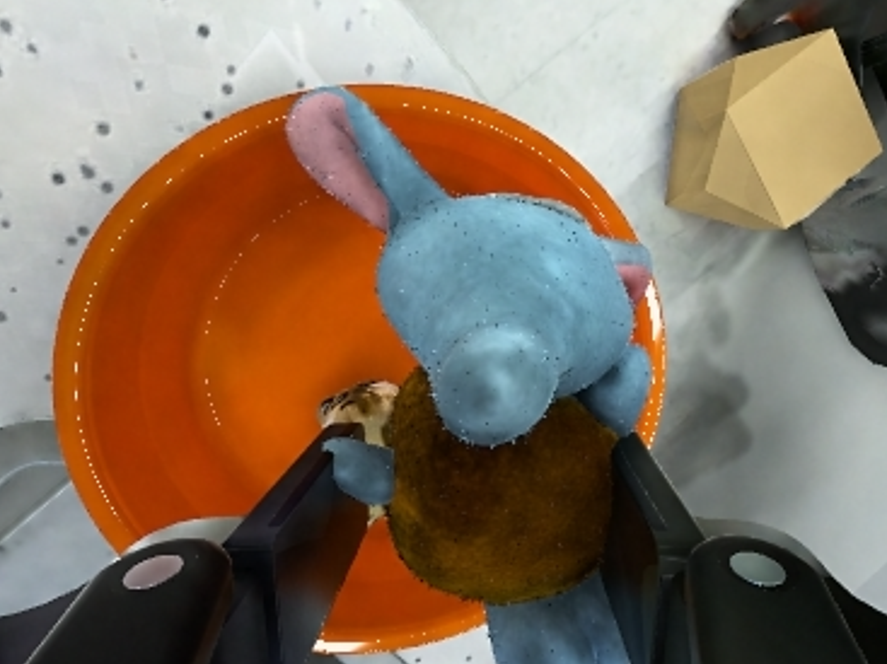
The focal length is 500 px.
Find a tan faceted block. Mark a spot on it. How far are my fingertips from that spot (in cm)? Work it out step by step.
Where the fingertips would meet: at (480, 473), depth: about 9.4 cm
Tan faceted block: at (767, 170), depth: about 63.5 cm
Forward = object depth - fingertip depth = 63.5 - 9.4 = 54.1 cm
Right of the fingertips: about 34.1 cm
Down from the fingertips: about -23.1 cm
Distance = sqrt(forward^2 + right^2 + down^2) = sqrt(54.1^2 + 34.1^2 + (-23.1)^2) = 68.0 cm
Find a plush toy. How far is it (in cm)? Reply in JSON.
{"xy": [491, 278], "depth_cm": 6.0}
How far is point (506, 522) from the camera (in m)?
0.07
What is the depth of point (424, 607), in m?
0.16
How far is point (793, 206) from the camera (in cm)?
65.3
